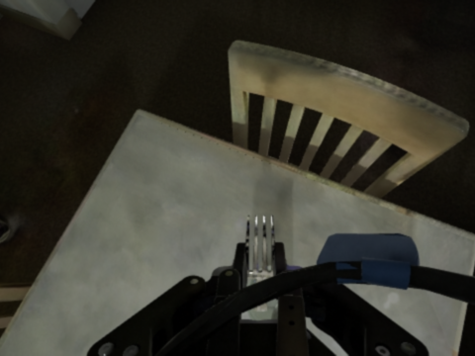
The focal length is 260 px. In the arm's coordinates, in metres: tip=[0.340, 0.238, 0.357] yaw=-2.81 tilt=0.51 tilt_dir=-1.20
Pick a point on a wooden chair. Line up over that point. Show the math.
Wooden chair: at (439, 134)
Going straight down, the gripper lands at: (266, 251)
Error right in the picture ≈ 0.287 m
Error up in the picture ≈ 0.183 m
Picture right, in the arm's axes = (cos(yaw), sin(yaw)) = (cos(-2.81), sin(-2.81)) = (-0.946, -0.326)
Picture up, in the arm's axes = (-sin(yaw), cos(yaw)) = (0.326, -0.946)
Move = error right · picture right + error up · picture up = 0.287 · (-0.946, -0.326) + 0.183 · (0.326, -0.946) = (-0.212, -0.267) m
Goal = tip + move = (0.340, 0.238) + (-0.212, -0.267) = (0.128, -0.029) m
Length of the move = √((-0.212)² + (-0.267)²) = 0.341 m
Lined up before the move (within 0.02 m)? 0.341 ≥ 0.02, so no
